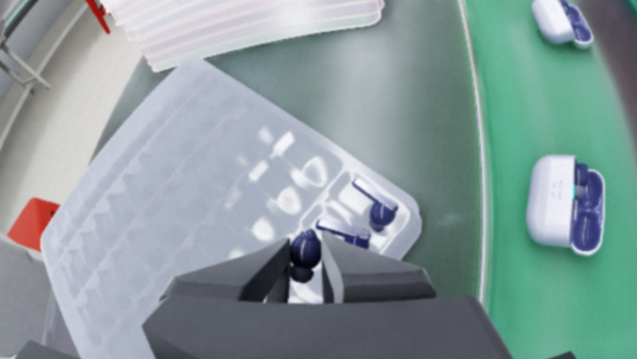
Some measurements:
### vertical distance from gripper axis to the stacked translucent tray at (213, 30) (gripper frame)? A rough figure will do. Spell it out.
Twelve centimetres up

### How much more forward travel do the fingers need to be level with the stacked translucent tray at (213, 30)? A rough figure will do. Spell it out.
Eighteen centimetres

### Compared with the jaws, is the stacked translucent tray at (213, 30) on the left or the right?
Left

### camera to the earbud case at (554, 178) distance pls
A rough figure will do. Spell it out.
Fifteen centimetres

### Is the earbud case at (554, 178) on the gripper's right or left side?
Right

